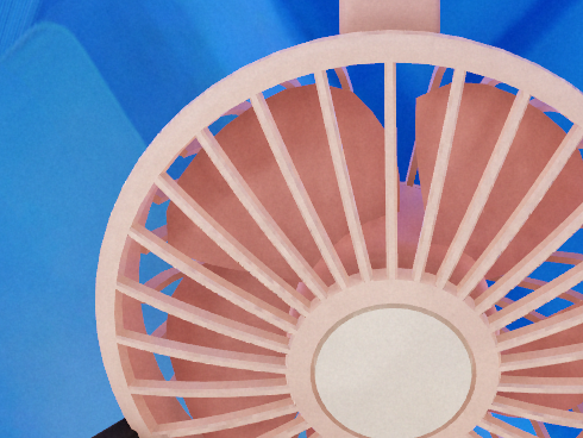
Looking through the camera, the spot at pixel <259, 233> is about 3.7 inches away.
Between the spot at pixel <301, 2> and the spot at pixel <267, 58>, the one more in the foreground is the spot at pixel <267, 58>.
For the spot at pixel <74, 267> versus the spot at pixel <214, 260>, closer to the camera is the spot at pixel <214, 260>.
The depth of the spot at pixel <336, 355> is 3.2 inches.
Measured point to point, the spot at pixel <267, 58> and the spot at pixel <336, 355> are 1.5 inches apart.
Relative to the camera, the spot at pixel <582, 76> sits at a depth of 4.4 inches.
